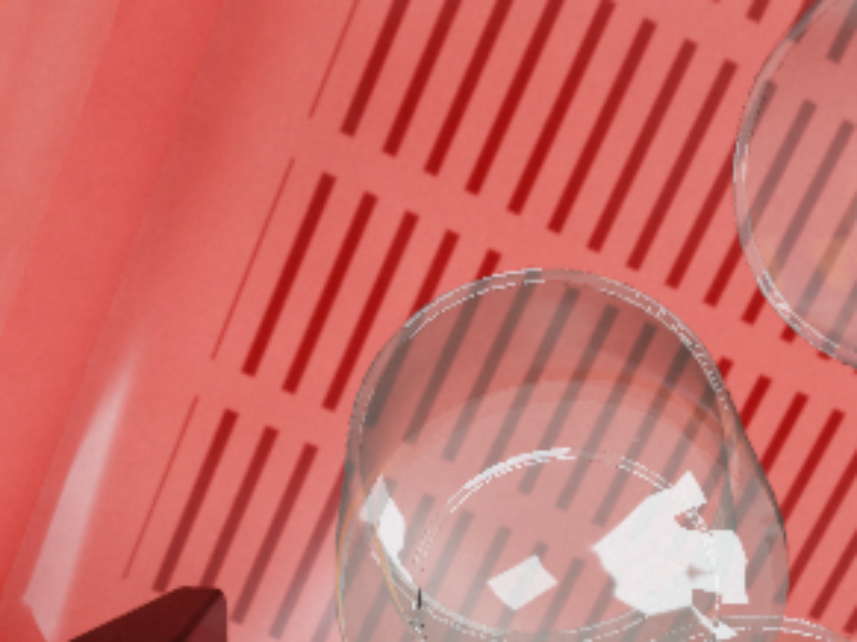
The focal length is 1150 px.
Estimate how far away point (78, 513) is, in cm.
15.8
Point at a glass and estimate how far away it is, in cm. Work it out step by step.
Pixel: (499, 575)
Endpoints: (336, 528), (785, 528)
Size in pixels = 785 − 336 = 449 px
Physical size ≈ 4.4 cm
Depth = focal length × physical size ÷ size in pixels = 1150 × 4.4 ÷ 449 = 11.3 cm
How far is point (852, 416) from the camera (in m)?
0.159
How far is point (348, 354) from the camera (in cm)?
15.4
